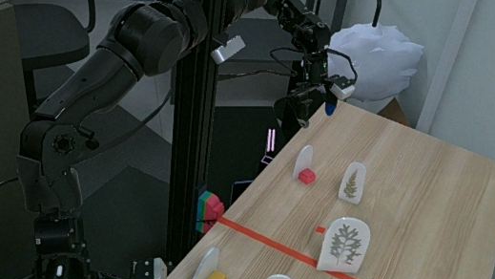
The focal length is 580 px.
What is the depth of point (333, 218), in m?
1.370
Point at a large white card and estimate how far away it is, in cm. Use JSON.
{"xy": [345, 242], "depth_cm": 118.7}
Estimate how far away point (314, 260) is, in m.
1.254
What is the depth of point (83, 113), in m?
0.833
